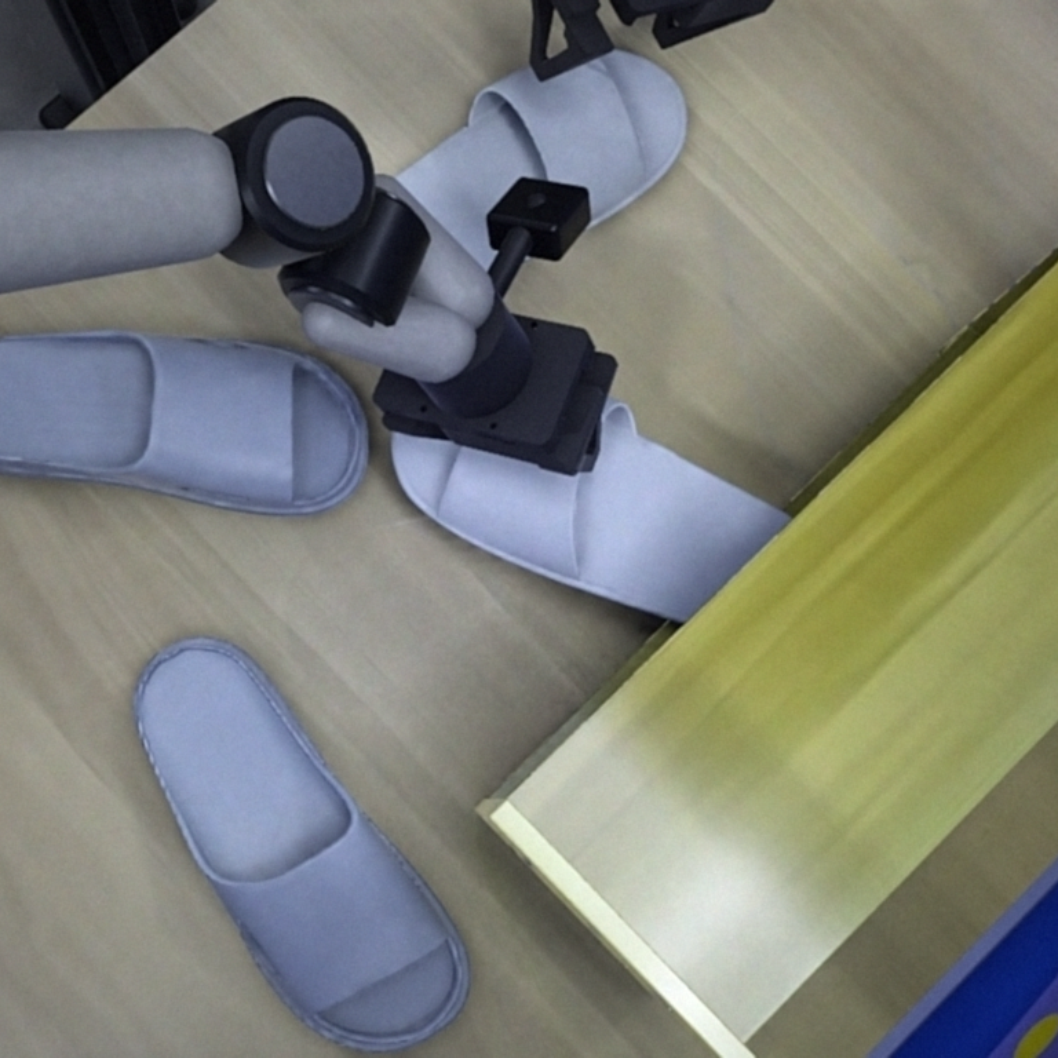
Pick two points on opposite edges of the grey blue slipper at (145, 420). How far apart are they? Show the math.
Physical span ~ 9.7 cm
Opposite edges: (136, 488), (158, 333)
Apparent span = sqrt((158 - 136)**2 + (488 - 333)**2) = 157 px
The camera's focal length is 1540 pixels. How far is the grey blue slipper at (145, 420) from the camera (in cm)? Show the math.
Depth = focal length * physical span / apparent span = 1540 * 9.7 / 157 = 95.1 cm
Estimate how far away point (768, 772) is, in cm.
70.4
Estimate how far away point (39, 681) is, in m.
0.94
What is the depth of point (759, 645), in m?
0.71
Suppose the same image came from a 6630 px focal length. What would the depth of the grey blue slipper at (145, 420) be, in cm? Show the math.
Depth = focal length * physical span / apparent span = 6630 * 9.7 / 157 = 409.6 cm
